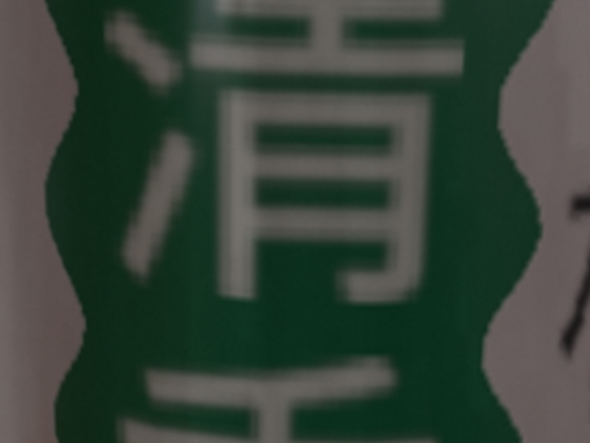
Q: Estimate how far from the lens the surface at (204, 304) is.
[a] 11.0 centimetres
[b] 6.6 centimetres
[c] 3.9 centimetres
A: b
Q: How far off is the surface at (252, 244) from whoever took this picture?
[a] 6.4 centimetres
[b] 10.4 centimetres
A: a
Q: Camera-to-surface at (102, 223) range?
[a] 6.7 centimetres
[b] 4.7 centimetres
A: a
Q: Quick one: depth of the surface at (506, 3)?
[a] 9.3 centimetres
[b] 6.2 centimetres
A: b
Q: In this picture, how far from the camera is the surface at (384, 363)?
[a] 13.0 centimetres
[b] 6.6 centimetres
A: b
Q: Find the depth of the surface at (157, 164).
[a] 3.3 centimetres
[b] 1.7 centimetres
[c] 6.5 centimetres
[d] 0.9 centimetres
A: c
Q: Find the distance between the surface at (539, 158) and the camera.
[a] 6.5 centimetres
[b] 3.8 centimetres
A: a
